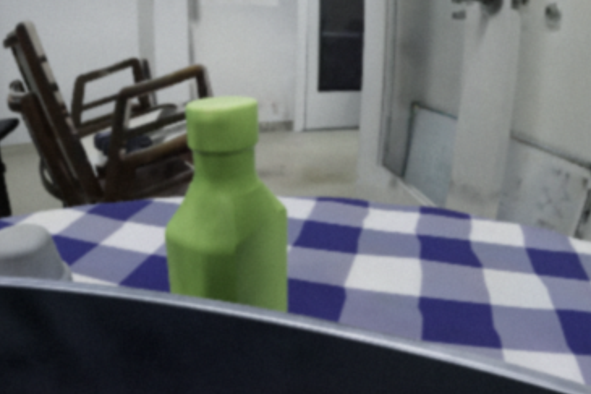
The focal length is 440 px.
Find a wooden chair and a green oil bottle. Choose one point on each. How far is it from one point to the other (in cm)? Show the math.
Wooden chair: pixel (29, 109), depth ≈ 88.7 cm
Green oil bottle: pixel (217, 242), depth ≈ 12.9 cm
Offset across the image ≈ 51.7 cm
Depth offset = 88.7 - 12.9 = 75.8 cm
Straight-line distance = sqrt(offset across the image^2 + depth offset^2) = sqrt(51.7^2 + 75.8^2) = 91.8 cm
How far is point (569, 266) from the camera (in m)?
0.253
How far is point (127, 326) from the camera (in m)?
0.061
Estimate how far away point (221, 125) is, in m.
0.125
